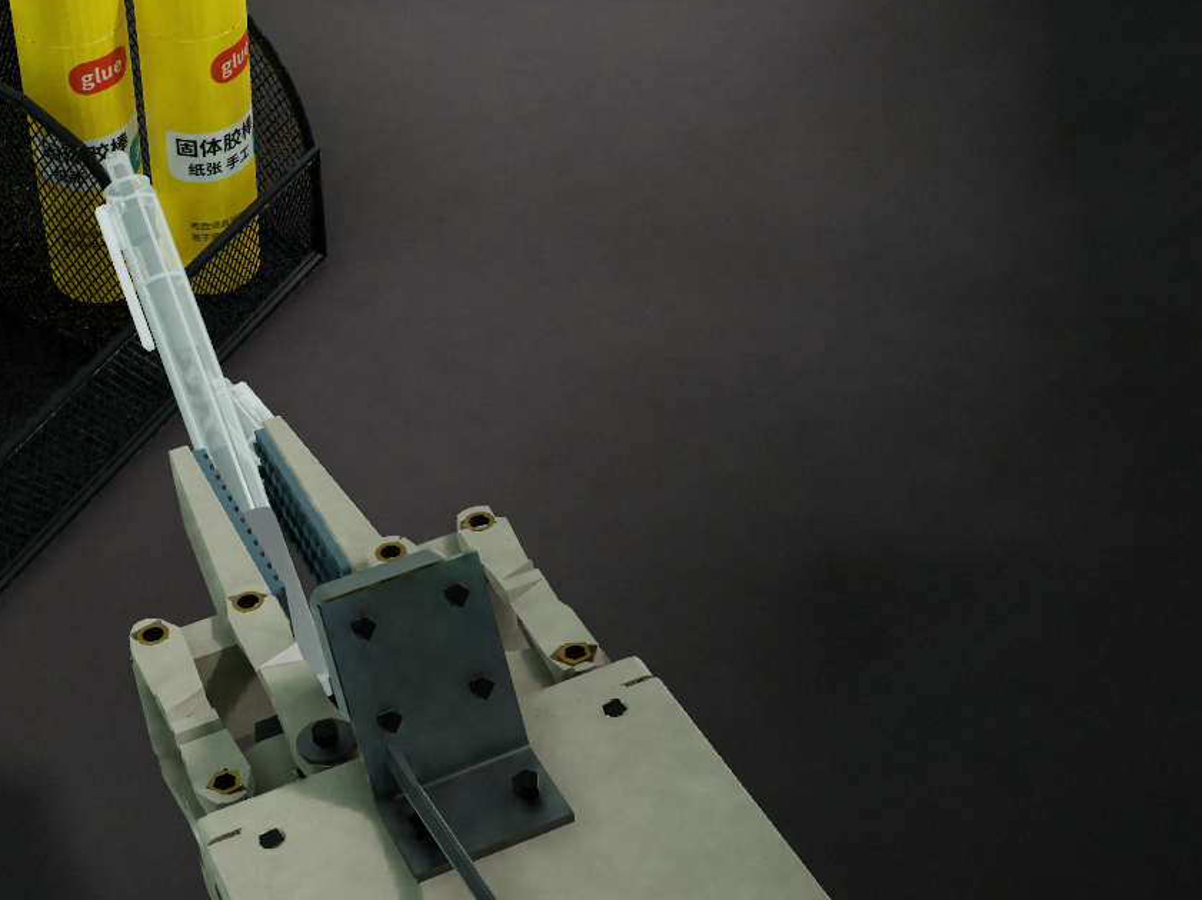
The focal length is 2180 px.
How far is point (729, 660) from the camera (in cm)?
58.1
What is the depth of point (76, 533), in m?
0.599
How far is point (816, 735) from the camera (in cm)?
56.6
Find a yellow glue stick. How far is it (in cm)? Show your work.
Location: (185, 87)
Opposite edges: (141, 70), (248, 60)
Size in pixels = sqrt((248 - 141)**2 + (70 - 60)**2) = 107 px
Real size ~ 3.0 cm
Depth = focal length * real size / size in pixels = 2180 * 3.0 / 107 = 61.1 cm
